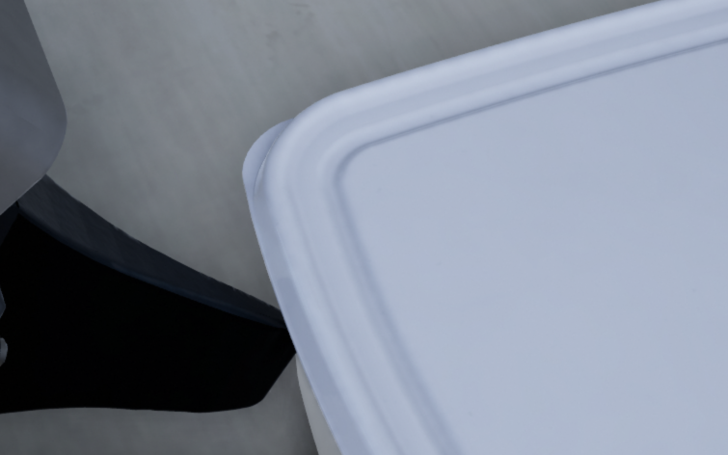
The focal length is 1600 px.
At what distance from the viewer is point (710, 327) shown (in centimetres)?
27.2

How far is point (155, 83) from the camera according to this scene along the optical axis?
407mm

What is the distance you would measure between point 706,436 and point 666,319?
24 mm

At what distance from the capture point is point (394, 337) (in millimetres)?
273

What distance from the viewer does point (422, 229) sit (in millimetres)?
288

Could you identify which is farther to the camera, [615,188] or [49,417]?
[49,417]

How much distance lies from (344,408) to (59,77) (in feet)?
0.59

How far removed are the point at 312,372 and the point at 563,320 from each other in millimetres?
44

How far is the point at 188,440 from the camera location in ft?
1.09

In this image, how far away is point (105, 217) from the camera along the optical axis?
1.230 feet

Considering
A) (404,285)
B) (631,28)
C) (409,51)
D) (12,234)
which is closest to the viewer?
(12,234)

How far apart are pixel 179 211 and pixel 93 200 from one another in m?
0.02

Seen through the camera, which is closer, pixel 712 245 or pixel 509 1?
pixel 712 245

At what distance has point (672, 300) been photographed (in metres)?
0.28

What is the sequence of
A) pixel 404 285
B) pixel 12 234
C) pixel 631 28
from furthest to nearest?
pixel 631 28
pixel 404 285
pixel 12 234

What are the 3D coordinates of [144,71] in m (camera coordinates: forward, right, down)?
(0.410, -0.056, -0.040)

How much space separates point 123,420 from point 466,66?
0.10m

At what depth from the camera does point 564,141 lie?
0.30m

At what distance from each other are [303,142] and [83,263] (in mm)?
54

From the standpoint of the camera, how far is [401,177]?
11.71 inches

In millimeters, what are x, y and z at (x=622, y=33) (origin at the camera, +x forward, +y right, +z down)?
(324, 52, -39)

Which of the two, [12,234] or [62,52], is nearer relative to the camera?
[12,234]

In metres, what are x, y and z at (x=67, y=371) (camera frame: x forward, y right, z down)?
(0.287, -0.053, 0.026)
